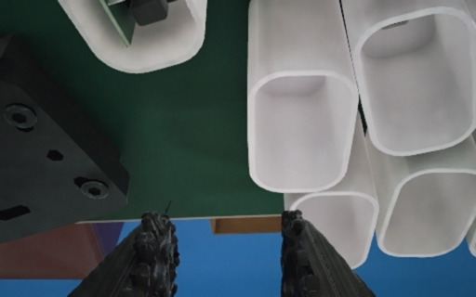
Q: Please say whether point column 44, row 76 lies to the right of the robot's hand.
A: no
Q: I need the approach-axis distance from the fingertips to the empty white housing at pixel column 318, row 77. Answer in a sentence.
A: I'd say 9.9 cm.
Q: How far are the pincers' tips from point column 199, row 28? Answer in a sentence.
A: Distance is 5.2 cm.
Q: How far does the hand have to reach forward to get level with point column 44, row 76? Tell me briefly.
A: 9.9 cm.
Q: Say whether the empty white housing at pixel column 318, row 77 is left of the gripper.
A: no
